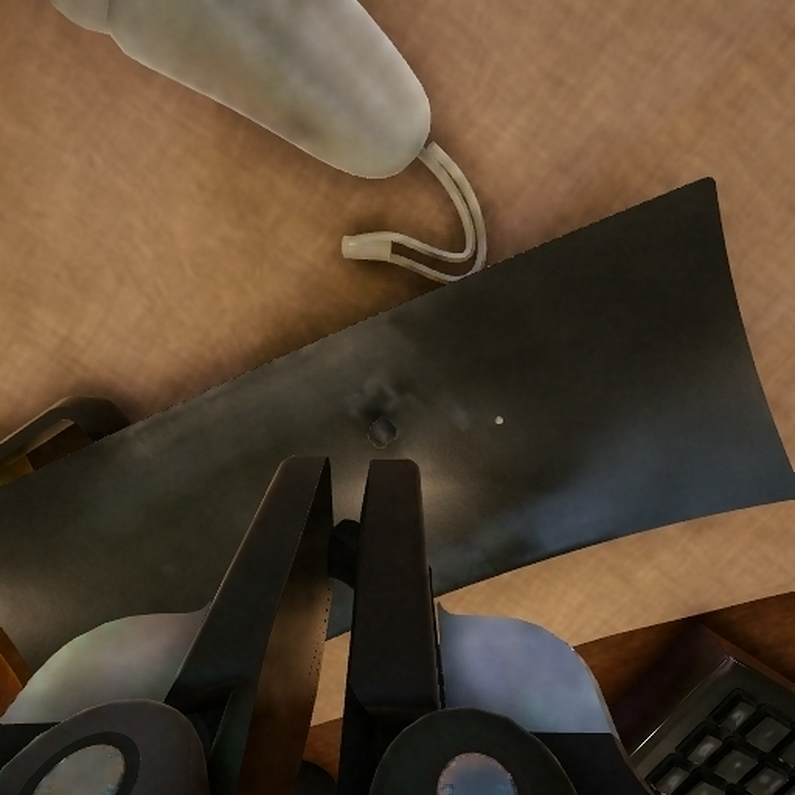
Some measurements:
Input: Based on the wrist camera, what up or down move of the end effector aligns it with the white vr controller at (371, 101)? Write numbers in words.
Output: Up: seven centimetres
